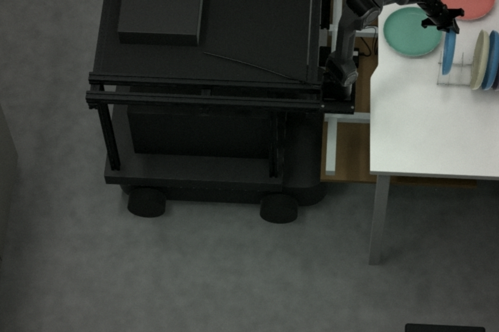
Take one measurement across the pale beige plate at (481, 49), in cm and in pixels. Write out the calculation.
Real size: about 19.2 cm
Edges: (475, 89), (485, 30)
Size in the image = sqrt((485 - 475)^2 + (89 - 30)^2) = 60 px
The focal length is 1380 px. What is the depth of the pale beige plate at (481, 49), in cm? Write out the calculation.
Depth = focal length * real size / size in the image = 1380 * 19.2 / 60 = 441.6 cm
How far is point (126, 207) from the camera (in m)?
5.193
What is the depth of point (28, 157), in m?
5.305
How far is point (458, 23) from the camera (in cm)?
468.4
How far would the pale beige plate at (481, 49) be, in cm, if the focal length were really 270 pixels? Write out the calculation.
Depth = focal length * real size / size in the image = 270 * 19.2 / 60 = 86.4 cm
